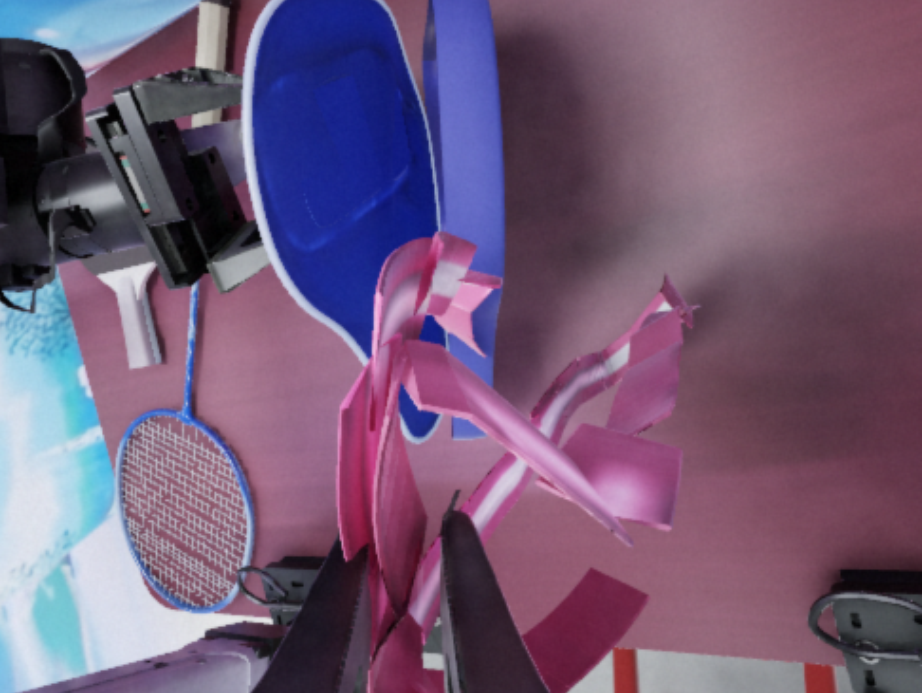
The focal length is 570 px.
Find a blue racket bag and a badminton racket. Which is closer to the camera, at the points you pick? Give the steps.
Blue racket bag: at (317, 80), depth ≈ 28.7 cm
Badminton racket: at (129, 542), depth ≈ 67.4 cm
Depths: 28.7 < 67.4
Closer: blue racket bag
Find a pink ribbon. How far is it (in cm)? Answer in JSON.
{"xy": [384, 505], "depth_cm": 8.1}
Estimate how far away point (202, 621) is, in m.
0.764
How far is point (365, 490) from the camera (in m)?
0.085
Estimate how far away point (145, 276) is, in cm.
58.8
